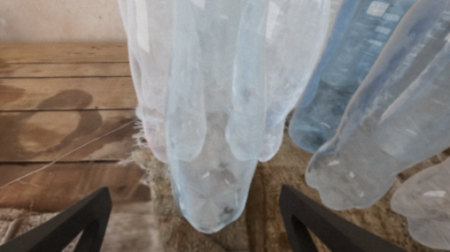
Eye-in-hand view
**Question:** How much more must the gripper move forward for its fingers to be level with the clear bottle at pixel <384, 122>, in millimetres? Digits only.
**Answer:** 30

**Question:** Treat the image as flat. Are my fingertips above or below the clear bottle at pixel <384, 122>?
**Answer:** below

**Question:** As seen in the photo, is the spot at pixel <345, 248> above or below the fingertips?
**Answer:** below

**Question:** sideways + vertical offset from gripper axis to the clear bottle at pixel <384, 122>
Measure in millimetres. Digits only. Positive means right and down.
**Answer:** 116, -27

